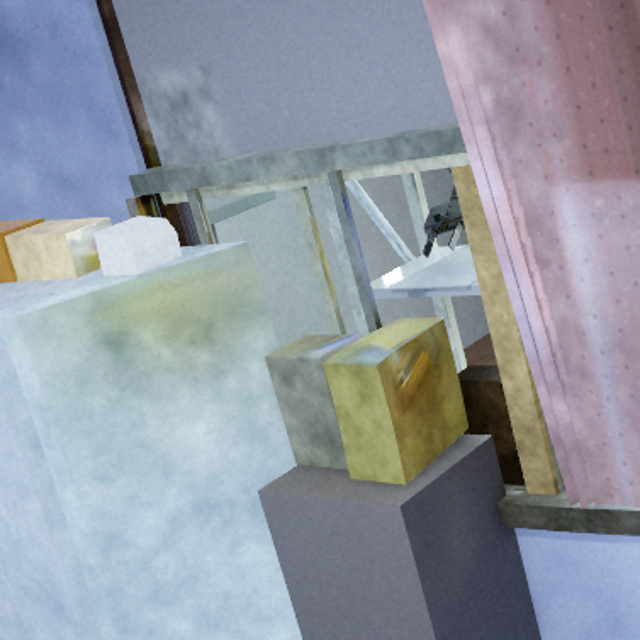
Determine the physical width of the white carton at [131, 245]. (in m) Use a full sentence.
The real width of the white carton at [131, 245] is roughly 0.21 m.
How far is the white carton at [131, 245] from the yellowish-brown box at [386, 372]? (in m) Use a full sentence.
As the crow flies, the white carton at [131, 245] to the yellowish-brown box at [386, 372] is 0.73 m.
